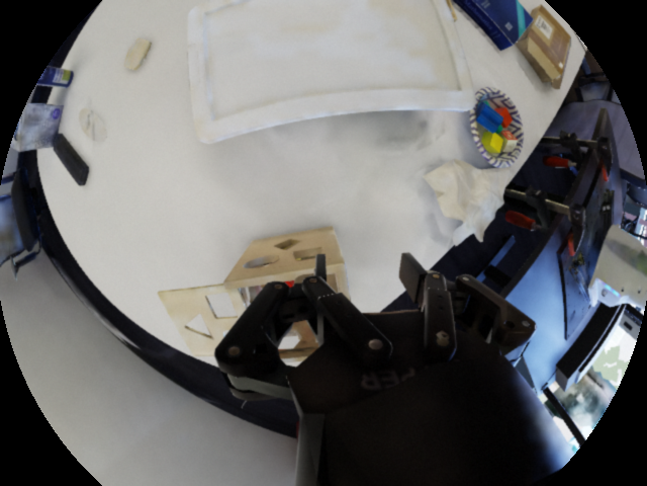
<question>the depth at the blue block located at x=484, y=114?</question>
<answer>26.0 cm</answer>
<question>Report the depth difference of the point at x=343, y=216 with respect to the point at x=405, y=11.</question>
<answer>20.6 cm</answer>
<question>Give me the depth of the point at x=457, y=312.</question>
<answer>11.5 cm</answer>
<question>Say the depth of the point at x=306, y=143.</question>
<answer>32.2 cm</answer>
